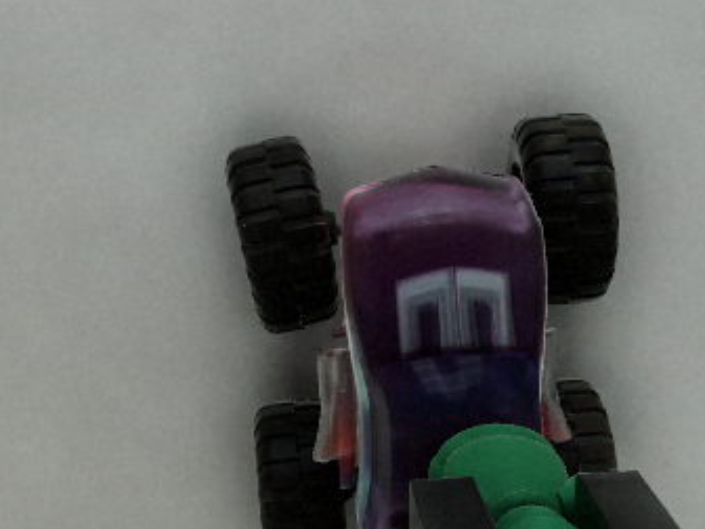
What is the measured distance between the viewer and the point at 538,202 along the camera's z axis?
0.685ft

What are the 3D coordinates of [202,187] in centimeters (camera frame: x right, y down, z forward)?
(-2.3, -1.1, 23.0)

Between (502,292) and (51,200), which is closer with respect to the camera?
(502,292)

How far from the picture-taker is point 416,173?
199 millimetres

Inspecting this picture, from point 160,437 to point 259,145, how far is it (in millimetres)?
54

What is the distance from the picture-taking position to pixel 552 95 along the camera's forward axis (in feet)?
0.76

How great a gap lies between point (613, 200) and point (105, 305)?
3.09 inches

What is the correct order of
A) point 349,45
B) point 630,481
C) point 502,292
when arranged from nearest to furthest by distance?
point 630,481 → point 502,292 → point 349,45

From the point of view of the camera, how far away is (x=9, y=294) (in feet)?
0.76

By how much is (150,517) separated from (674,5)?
114 mm

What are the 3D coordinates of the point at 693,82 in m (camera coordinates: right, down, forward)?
(0.052, -0.028, 0.234)

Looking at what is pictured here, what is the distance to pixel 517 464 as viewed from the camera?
0.17m

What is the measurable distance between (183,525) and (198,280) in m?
0.04

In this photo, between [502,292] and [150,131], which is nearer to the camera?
[502,292]

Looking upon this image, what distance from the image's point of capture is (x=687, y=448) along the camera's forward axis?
0.819 ft

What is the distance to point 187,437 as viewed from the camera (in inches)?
9.45

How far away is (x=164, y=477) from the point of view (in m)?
0.24
